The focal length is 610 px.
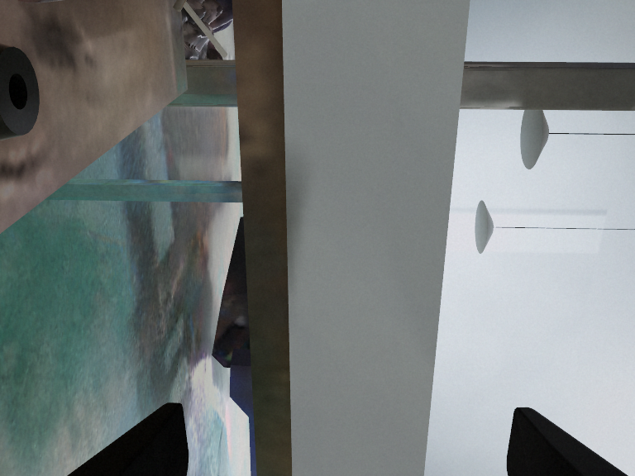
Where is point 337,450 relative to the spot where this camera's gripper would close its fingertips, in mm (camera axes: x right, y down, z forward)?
(-3, -7, -31)

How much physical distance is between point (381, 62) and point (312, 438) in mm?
49

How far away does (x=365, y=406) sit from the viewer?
0.258 feet

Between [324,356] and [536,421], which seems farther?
[536,421]

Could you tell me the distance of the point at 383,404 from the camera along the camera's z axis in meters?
0.078

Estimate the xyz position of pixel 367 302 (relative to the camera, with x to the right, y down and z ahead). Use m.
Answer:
(0.006, 0.008, 0.072)

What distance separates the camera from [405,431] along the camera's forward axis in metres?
0.080

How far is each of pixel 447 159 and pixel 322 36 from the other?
0.018 meters

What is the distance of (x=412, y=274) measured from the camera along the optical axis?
70 millimetres

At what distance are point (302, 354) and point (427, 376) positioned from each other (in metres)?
0.016

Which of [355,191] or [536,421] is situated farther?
[536,421]

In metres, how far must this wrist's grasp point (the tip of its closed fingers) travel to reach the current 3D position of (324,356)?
0.043

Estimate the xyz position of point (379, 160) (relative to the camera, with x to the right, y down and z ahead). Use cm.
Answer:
(0.7, -0.8, 6.5)

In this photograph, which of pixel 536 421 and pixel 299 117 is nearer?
pixel 299 117

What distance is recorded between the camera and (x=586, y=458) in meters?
0.086

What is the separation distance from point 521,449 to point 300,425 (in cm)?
4.6

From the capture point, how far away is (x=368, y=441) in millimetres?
81

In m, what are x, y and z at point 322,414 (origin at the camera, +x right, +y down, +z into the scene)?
(0.001, 0.023, 0.079)

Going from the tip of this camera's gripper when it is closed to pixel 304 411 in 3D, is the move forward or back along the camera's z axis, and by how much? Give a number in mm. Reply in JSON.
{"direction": "back", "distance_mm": 33}

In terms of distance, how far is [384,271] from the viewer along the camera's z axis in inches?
2.77

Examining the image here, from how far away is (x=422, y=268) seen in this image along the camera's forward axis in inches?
2.76

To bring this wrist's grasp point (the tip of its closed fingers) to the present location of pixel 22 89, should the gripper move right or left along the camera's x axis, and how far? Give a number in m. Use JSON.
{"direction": "left", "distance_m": 0.160}

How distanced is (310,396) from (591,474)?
0.039m

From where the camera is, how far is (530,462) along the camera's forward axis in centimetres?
9.9
